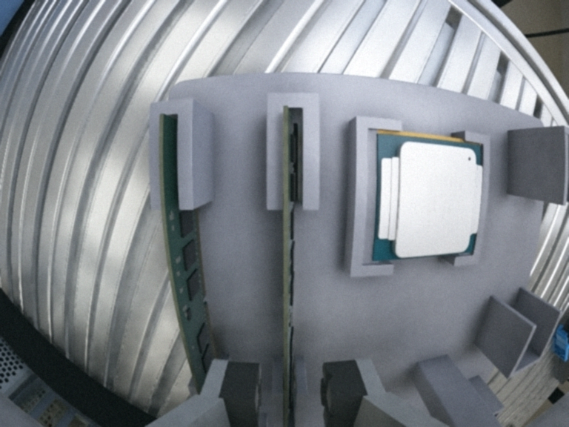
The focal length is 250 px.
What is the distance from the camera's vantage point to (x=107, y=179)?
99 millimetres

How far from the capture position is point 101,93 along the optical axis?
0.092m

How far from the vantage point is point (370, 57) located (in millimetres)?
90

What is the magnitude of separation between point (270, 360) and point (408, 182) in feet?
0.337

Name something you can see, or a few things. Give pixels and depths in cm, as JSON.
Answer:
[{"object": "ram stick", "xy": [290, 282], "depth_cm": 8.1}, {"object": "silver cpu", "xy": [423, 202], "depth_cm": 8.3}]

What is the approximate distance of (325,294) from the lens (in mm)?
103

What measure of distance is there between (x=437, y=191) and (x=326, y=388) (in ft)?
0.259

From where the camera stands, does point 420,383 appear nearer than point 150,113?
No

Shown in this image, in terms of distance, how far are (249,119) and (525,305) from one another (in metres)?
0.189

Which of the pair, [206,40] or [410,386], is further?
[410,386]

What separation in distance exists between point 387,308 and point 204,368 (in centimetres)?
8.6

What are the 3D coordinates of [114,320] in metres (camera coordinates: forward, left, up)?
(0.117, 0.102, -0.064)

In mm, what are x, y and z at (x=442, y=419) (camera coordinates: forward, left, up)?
(73, -75, -98)

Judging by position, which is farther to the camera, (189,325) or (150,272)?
(150,272)

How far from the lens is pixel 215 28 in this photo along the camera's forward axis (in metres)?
0.088

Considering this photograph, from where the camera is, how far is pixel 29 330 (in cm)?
10.7

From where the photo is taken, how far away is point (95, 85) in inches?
3.57

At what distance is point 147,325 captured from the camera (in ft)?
0.373
